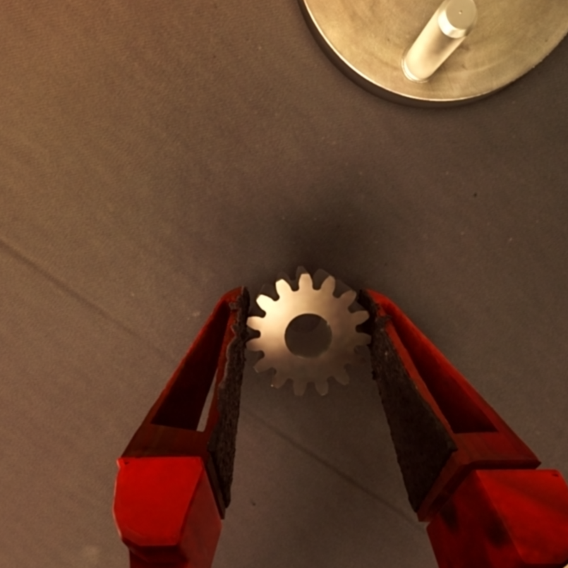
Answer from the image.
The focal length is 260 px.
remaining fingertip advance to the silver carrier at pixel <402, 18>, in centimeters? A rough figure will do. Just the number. 7
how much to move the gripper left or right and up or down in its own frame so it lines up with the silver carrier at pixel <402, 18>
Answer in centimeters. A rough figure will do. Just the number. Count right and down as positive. [4, -10]
